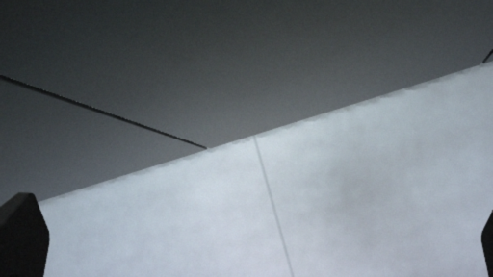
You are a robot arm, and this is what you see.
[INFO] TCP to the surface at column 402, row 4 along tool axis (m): 0.314
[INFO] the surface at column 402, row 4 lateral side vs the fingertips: right
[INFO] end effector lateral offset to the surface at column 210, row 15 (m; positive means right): -0.028
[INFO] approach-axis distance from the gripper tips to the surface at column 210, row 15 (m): 0.242
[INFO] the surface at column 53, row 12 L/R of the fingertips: left
